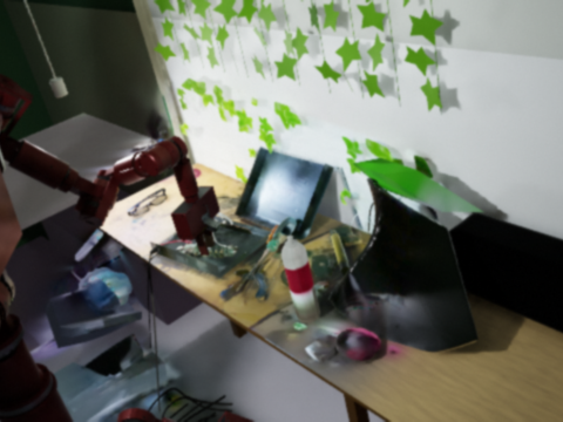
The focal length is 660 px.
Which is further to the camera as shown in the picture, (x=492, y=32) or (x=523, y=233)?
(x=523, y=233)

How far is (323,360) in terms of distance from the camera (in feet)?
4.276

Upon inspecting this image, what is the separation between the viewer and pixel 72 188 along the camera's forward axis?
1679 mm

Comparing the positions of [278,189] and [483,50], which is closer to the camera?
[483,50]

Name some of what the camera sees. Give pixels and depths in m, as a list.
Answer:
- black upright panel [407,280]: 1.319 m
- blue handle pliers [258,278]: 1.587 m
- green handle screwdriver [287,229]: 1.692 m

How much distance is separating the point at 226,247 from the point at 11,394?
23.98 inches

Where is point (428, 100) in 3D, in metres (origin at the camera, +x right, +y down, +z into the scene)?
(0.297, -0.224, 1.317)

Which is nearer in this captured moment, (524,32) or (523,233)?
(524,32)

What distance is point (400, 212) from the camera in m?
1.360

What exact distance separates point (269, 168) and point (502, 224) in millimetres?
760

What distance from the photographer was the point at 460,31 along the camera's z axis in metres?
1.224

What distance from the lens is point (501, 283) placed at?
4.213ft

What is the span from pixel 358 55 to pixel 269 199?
0.582 metres

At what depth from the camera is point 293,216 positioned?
1.775m

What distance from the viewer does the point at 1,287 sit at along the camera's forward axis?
4.495 ft

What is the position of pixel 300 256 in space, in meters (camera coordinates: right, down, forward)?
(0.040, 0.092, 1.343)

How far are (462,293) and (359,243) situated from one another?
44.2cm

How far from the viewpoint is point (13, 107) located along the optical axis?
1.532m
